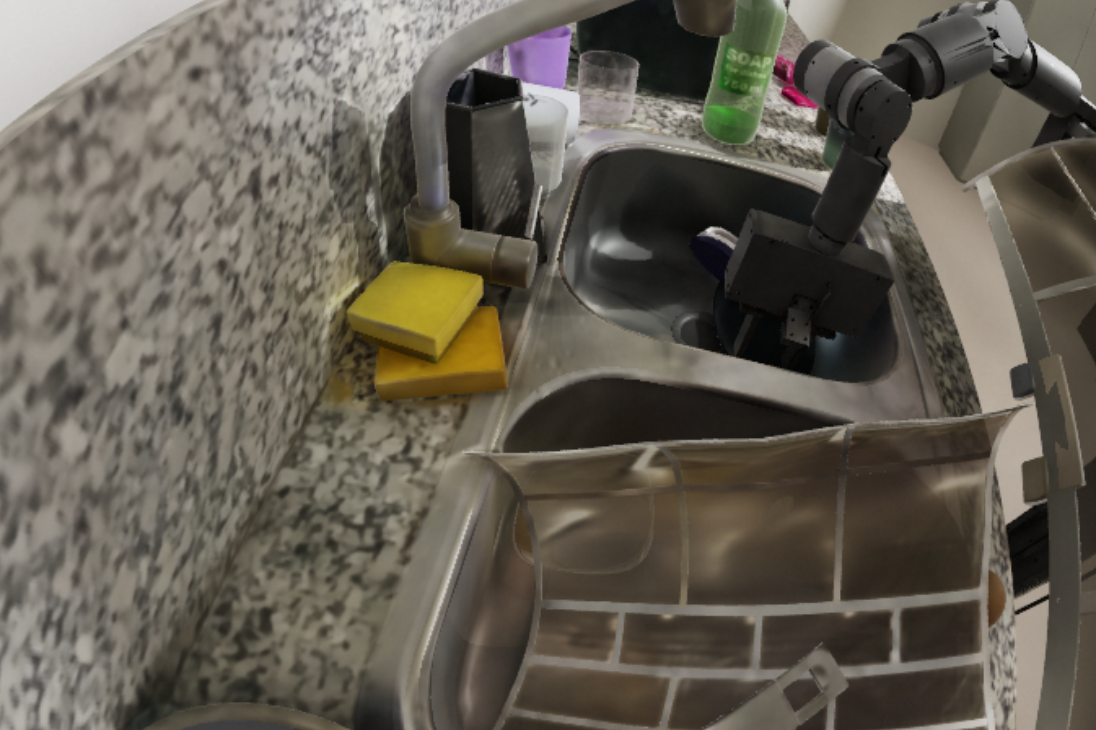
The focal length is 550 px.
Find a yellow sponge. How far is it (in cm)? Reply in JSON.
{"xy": [434, 294], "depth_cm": 41.9}
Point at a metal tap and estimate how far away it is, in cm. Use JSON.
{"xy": [479, 258], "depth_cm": 43.1}
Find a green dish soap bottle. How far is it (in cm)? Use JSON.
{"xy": [732, 67], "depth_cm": 60.4}
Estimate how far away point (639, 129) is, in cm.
71.0
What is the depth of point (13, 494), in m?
0.164
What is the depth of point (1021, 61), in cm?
33.9
